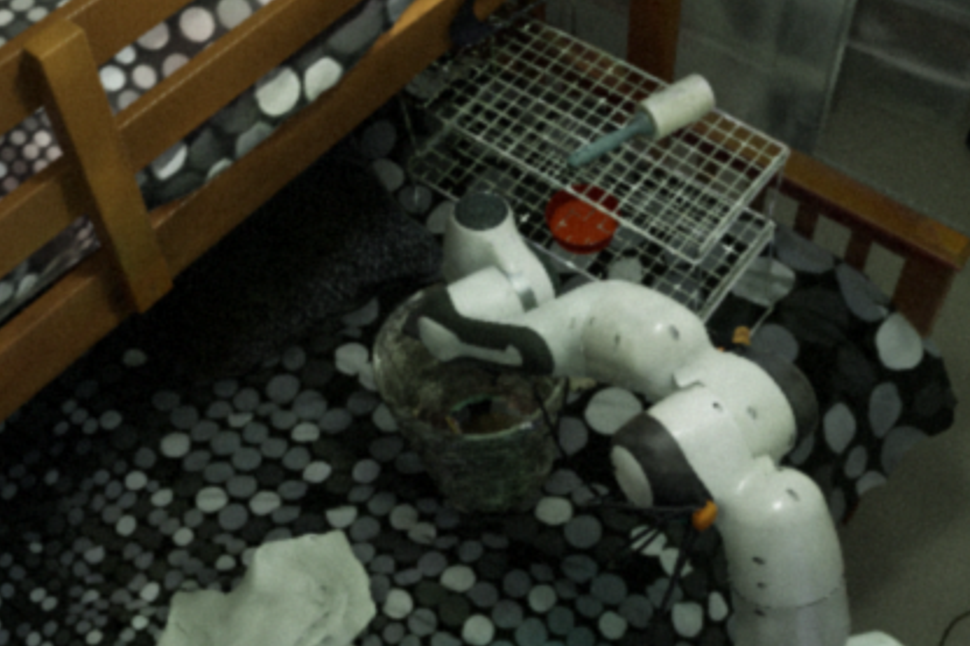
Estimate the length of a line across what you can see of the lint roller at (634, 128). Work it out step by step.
True size: about 23.5 cm
Endpoints: (570, 163), (711, 87)
Apparent size = sqrt((711 - 570)^2 + (163 - 87)^2) = 160 px
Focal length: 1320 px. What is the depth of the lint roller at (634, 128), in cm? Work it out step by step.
Distance from the camera = focal length * true size / apparent size = 1320 * 23.5 / 160 = 193.9 cm
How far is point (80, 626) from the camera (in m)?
1.852
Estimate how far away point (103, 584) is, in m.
1.921
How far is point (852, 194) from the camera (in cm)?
212.1
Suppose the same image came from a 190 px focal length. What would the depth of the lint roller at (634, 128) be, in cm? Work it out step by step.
Distance from the camera = focal length * true size / apparent size = 190 * 23.5 / 160 = 27.9 cm
